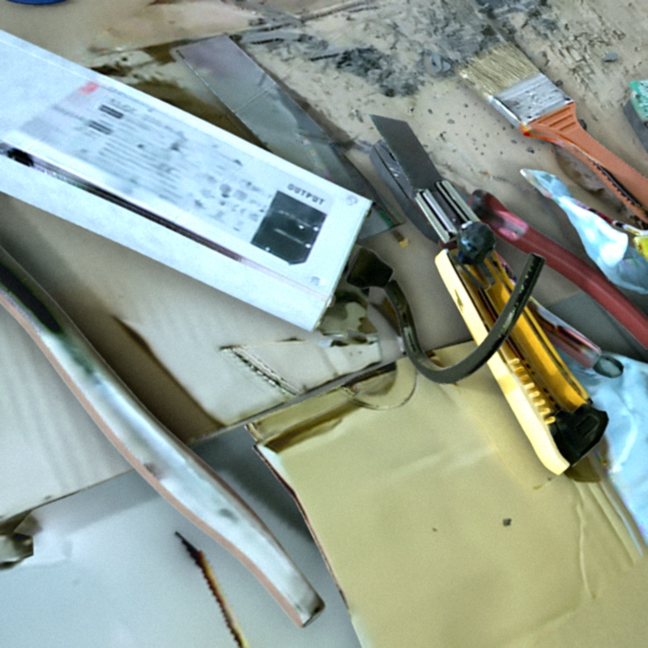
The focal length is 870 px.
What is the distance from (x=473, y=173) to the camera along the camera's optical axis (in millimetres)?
463

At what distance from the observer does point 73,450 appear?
0.35 m

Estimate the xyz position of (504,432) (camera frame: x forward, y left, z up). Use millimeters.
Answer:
(379, -79, -47)

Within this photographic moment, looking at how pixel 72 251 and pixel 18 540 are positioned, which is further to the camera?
pixel 72 251

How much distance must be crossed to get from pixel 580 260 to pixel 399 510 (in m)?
0.17

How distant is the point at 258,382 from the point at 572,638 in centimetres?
16.4

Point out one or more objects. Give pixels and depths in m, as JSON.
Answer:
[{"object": "hammer", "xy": [101, 387], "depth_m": 0.349}, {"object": "orange handled paint brush", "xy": [526, 98], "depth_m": 0.484}, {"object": "red handled pliers", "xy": [577, 267], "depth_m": 0.426}, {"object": "yellow box cutter", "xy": [466, 264], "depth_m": 0.394}, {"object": "white electronic box", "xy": [108, 139], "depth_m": 0.377}]

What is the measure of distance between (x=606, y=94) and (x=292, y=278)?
256 millimetres

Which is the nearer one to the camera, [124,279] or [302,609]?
[302,609]

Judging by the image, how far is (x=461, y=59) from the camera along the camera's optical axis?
0.51 meters

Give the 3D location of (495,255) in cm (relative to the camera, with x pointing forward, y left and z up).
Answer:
(40.0, -7.9, 3.2)

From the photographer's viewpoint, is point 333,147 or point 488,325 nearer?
point 488,325

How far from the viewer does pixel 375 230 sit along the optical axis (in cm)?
43.1

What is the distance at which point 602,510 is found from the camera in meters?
0.37

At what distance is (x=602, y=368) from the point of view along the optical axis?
1.288 feet

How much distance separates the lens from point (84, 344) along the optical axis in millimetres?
360

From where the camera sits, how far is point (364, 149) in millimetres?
460

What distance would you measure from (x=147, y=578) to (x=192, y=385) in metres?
0.08
